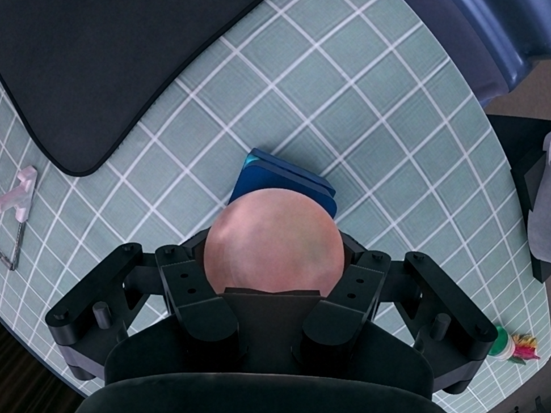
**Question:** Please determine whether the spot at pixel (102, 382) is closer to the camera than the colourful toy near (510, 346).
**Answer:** no

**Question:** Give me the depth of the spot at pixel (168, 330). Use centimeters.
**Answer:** 6.5 centimeters

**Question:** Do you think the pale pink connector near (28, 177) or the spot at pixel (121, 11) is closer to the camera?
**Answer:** the spot at pixel (121, 11)

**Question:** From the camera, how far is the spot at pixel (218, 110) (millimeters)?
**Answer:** 203 millimeters

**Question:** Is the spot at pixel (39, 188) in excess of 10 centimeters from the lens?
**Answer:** yes

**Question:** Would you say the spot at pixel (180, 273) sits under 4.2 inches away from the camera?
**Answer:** yes

